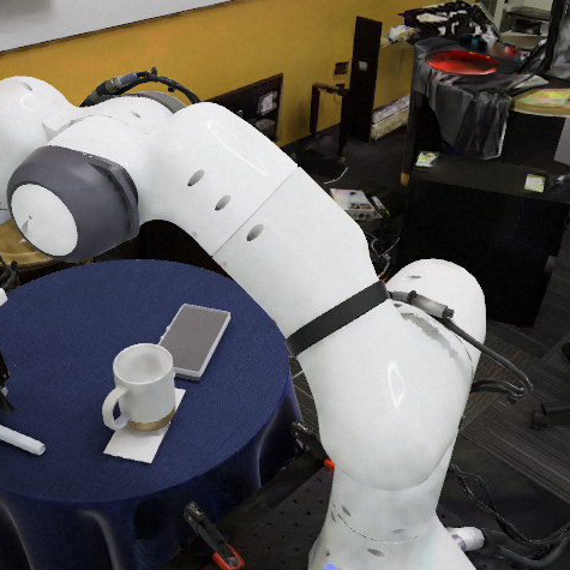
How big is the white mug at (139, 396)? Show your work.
Physical size ~ 12.9 cm
Edges: (139, 344), (139, 430)
Size in the image = 430 - 344 = 86 px
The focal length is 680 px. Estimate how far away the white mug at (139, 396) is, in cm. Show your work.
Distance from the camera = focal length * physical size / size in the image = 680 * 12.9 / 86 = 102.0 cm
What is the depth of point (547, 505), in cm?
93.9
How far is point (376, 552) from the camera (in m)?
0.69
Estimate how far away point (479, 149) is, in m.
2.31
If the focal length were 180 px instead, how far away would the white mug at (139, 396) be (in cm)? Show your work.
Distance from the camera = focal length * physical size / size in the image = 180 * 12.9 / 86 = 27.0 cm
